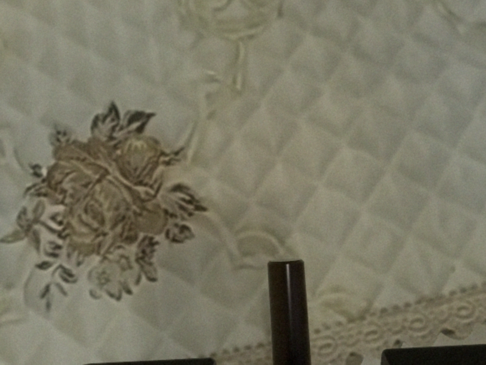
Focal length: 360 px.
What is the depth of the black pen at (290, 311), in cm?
13.3
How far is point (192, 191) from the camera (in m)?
0.224
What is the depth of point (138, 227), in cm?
22.0
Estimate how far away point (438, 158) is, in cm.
22.3
